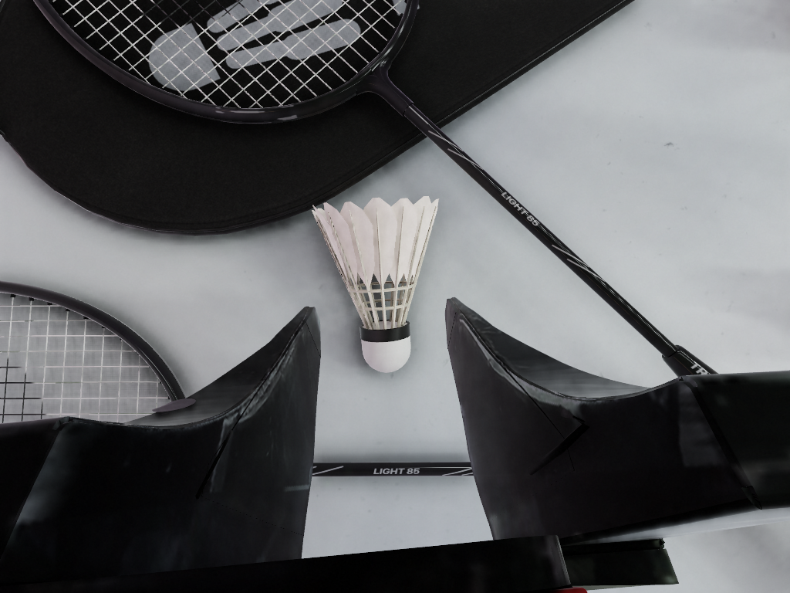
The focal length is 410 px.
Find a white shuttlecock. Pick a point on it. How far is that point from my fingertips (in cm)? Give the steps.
Where the fingertips would meet: at (378, 296), depth ≈ 14.4 cm
White shuttlecock: at (389, 248), depth ≈ 19.0 cm
Ahead = object depth - fingertip depth = 19.0 - 14.4 = 4.6 cm
Right of the fingertips ≈ 0.3 cm
Down from the fingertips ≈ -2.2 cm
Distance = √(ahead² + right² + down²) = √(4.6² + 0.3² + (-2.2)²) = 5.1 cm
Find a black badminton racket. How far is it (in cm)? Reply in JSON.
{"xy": [161, 368], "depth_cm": 21.8}
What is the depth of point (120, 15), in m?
0.232
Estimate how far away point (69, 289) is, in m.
0.234
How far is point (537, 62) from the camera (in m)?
0.239
